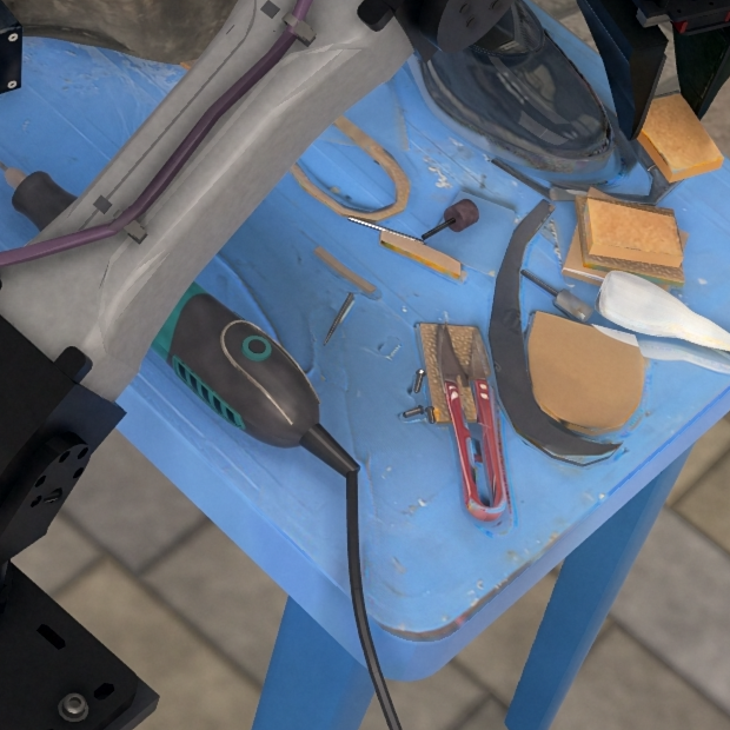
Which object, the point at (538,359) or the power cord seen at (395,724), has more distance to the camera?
the point at (538,359)

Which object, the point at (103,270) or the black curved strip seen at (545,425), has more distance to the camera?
the black curved strip seen at (545,425)

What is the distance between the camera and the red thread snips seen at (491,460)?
approx. 1117 millimetres

